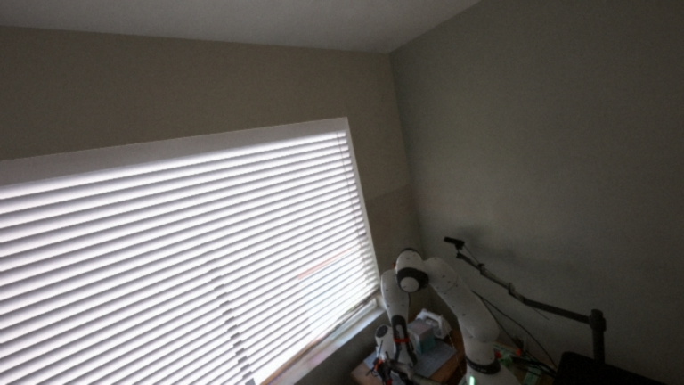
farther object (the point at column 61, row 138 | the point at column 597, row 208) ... the point at column 597, row 208
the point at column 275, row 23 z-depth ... 108 centimetres
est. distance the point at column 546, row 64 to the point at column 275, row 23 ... 122 centimetres
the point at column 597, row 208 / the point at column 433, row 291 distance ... 122 centimetres
